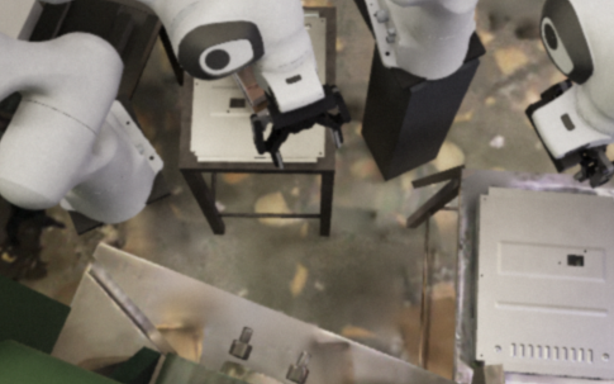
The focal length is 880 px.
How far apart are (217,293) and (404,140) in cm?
73.2

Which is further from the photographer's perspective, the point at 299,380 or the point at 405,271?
the point at 405,271

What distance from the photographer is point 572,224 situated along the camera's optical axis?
1464 millimetres

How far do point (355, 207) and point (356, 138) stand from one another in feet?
0.578

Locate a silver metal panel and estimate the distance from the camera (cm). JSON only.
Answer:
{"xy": [584, 312], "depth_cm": 142.6}

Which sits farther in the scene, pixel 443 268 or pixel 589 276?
pixel 443 268

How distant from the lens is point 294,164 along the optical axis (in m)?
1.580

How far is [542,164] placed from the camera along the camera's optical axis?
218.4cm

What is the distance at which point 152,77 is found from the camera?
7.382 feet

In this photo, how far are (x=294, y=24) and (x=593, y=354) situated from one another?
28.48 inches

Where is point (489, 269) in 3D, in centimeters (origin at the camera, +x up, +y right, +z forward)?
(-12.7, 30.0, 144.4)

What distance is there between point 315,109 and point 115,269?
1.239 ft

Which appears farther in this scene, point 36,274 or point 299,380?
point 36,274

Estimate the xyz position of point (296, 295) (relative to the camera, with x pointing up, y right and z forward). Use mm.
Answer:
(-248, -24, 2107)

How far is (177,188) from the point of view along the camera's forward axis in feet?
7.140

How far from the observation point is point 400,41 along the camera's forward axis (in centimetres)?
151.0

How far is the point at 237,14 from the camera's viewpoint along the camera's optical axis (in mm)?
1112

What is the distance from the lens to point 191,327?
1267 mm
